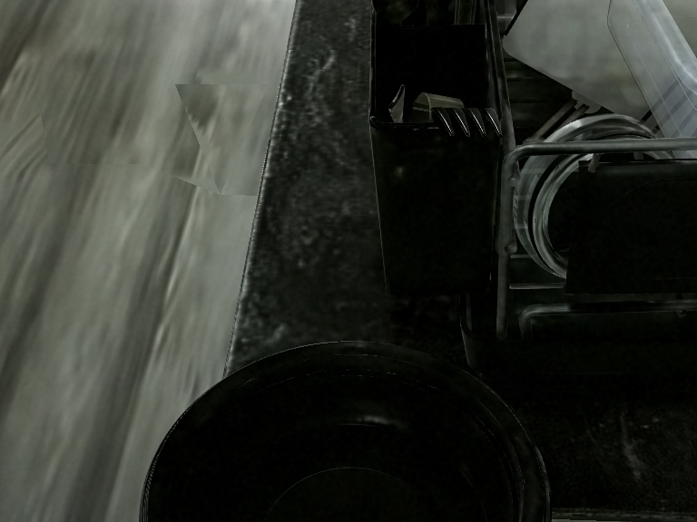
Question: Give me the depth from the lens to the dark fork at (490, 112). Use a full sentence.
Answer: The z-distance from the camera to the dark fork at (490, 112) is 49.1 cm.

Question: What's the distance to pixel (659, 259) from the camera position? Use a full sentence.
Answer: The camera is separated from pixel (659, 259) by 53.9 cm.

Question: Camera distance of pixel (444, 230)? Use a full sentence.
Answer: The depth at pixel (444, 230) is 56.2 cm.

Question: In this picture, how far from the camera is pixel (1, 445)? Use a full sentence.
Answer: The distance between the camera and pixel (1, 445) comes out to 168.3 cm.

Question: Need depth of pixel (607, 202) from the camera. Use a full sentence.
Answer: From the viewpoint of this photo, pixel (607, 202) is 51.7 cm away.

